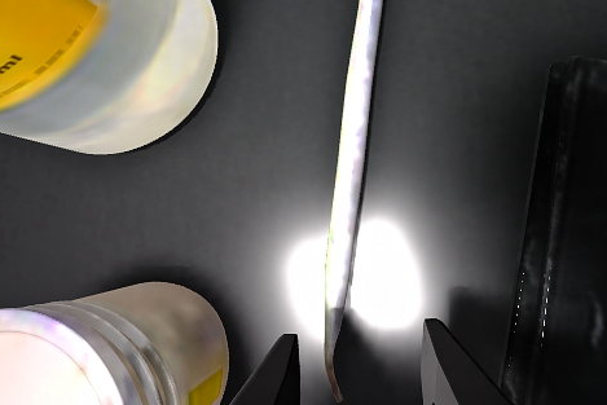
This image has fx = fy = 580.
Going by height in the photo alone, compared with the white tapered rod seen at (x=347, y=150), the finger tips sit lower.
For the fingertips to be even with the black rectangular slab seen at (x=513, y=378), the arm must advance 1.2 cm.
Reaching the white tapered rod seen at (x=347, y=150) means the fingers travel 0.3 cm to the left, 2.1 cm up and 4.6 cm forward.
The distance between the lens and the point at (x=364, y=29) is 15.0 cm.
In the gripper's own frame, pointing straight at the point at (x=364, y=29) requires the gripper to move up.
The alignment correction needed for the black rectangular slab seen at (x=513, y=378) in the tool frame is 3.5 cm to the right and 2.1 cm down.
